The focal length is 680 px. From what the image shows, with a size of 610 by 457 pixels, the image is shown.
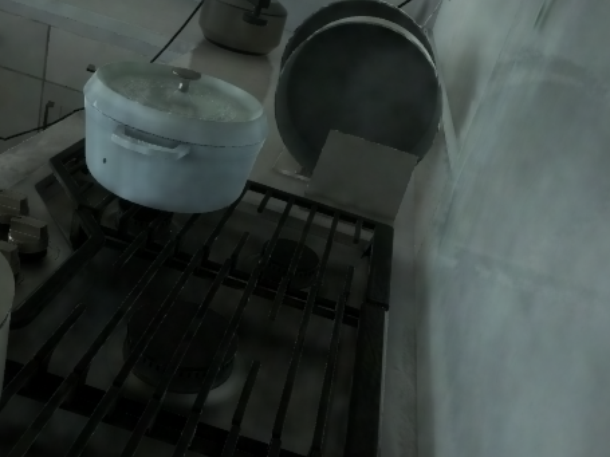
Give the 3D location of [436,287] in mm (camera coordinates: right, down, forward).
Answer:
(160, 72, 825)

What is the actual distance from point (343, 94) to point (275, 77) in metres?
0.61

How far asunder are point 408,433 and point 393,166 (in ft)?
1.75

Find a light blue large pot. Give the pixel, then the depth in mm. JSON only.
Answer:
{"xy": [144, 173], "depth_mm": 813}

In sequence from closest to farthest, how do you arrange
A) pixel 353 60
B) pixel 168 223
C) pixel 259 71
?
pixel 168 223 → pixel 353 60 → pixel 259 71

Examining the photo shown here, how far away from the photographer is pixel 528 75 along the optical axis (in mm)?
710

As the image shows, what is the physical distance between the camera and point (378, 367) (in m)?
0.69

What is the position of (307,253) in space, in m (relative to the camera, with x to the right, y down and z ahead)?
(0.004, 0.035, 0.922)

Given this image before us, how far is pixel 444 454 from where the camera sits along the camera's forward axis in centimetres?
57.1

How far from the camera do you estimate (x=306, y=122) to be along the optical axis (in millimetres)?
1296

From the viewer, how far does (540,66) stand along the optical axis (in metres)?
0.67

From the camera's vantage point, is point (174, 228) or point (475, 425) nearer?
point (475, 425)

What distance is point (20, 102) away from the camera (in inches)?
81.90

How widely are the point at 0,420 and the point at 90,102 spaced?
0.40m

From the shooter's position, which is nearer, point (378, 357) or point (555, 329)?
point (555, 329)

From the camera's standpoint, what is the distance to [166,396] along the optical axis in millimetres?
651

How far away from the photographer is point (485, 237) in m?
0.67

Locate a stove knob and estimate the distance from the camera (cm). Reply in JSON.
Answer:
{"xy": [0, 213], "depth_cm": 77.3}

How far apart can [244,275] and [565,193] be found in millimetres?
431
